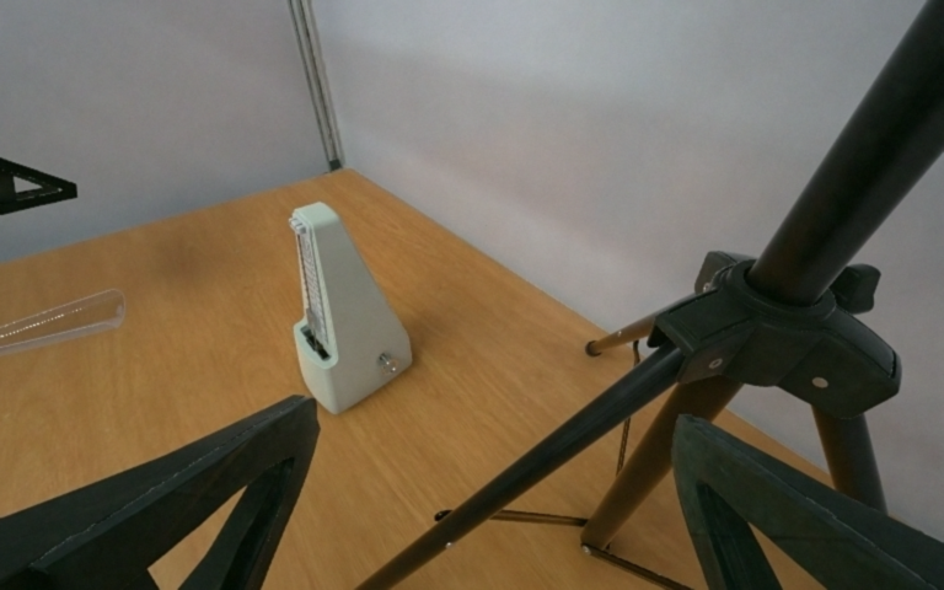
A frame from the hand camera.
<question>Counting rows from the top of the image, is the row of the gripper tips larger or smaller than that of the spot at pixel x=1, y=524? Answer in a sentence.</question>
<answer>The row number is smaller for the gripper tips.</answer>
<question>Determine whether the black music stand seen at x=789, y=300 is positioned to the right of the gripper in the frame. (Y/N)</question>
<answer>Y.</answer>
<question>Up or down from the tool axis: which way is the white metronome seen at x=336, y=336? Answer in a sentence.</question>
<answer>For pointing at the white metronome seen at x=336, y=336, the required vertical shift in the end effector's frame is down.</answer>
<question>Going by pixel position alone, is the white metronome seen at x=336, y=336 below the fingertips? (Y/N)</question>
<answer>N.</answer>
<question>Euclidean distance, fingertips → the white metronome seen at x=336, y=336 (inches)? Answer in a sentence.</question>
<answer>The Euclidean distance from the gripper fingertips to the white metronome seen at x=336, y=336 is 10.7 inches.</answer>
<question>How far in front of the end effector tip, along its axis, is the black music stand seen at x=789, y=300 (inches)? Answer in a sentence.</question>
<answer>The along-axis distance from the fingertips to the black music stand seen at x=789, y=300 works out to 1.3 inches.</answer>
